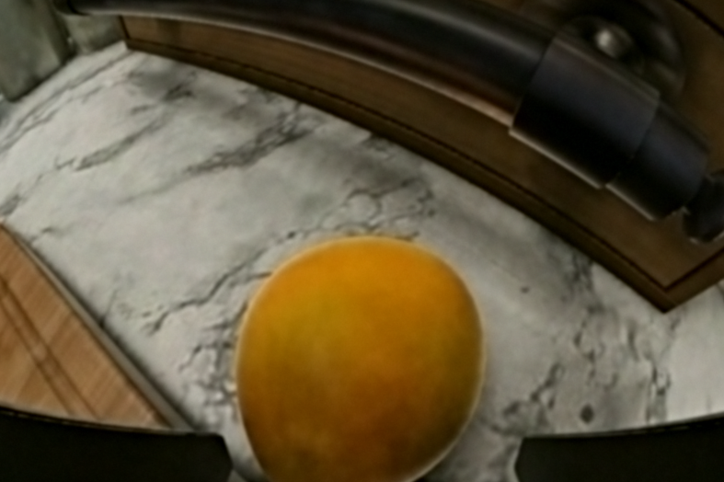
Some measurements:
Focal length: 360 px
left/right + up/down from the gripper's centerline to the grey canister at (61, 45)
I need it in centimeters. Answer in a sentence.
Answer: The planar move that aligns the end effector with the grey canister at (61, 45) is 28.8cm to the left and 21.5cm up.
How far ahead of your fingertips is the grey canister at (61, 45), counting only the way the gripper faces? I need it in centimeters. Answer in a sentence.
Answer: Along the gripper's pointing direction, the grey canister at (61, 45) lies ahead of the fingertips by 18.2cm.
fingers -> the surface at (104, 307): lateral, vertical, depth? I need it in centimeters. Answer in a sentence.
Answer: The displacement from the fingertips to the surface at (104, 307) in the end-effector frame is 10.5cm to the left, 2.1cm up and 4.1cm forward.
